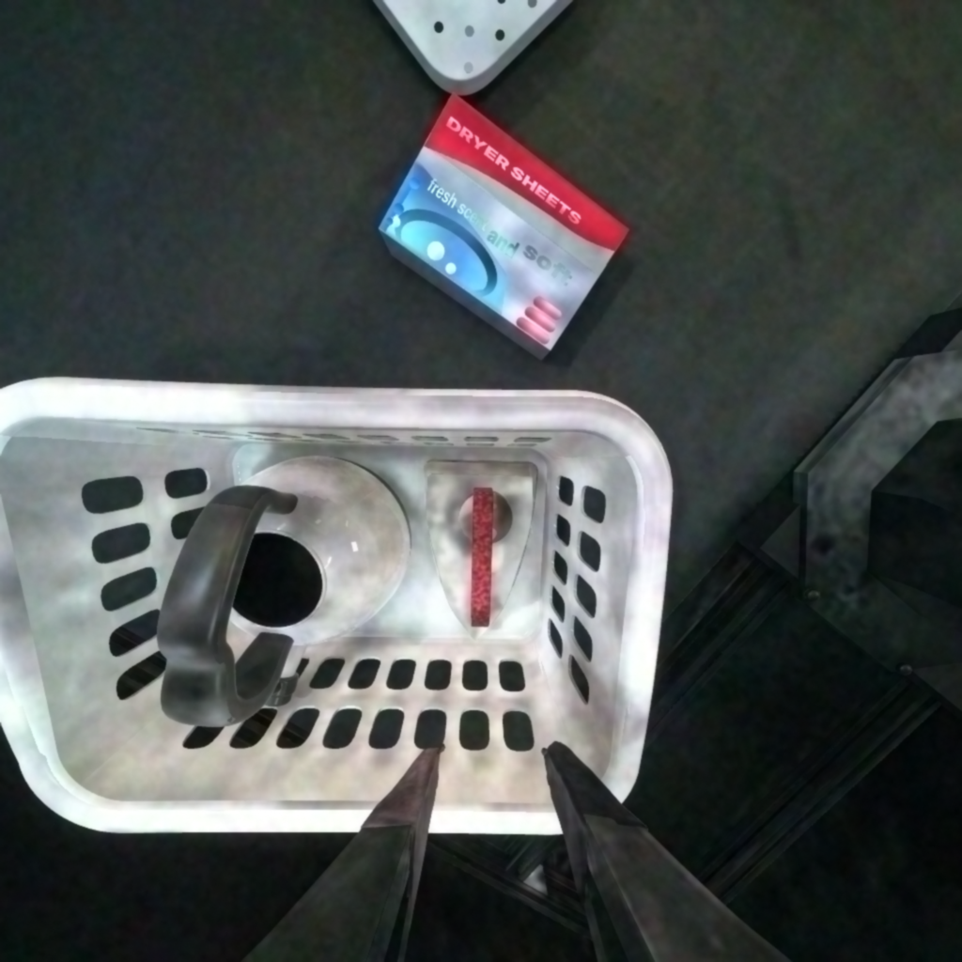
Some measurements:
The side-to-side move that centers the gripper on the rounded handled container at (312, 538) is 3.6 in to the left.
The remaining forward travel before the fingers are even with the surface at (556, 182) is 4.6 in.
The left-right offset of the surface at (627, 217) with respect to the end effector is 3.6 in to the right.
Before approaching the surface at (556, 182), the arm must first move 1.5 in to the right and 9.3 in up.
Compared with the jaws, the surface at (541, 674) is off to the right.
Along the tool axis, the rounded handled container sits beyond the tool tip by 2.9 in.
Along the gripper's pointing direction, the surface at (627, 217) lies ahead of the fingertips by 5.8 in.
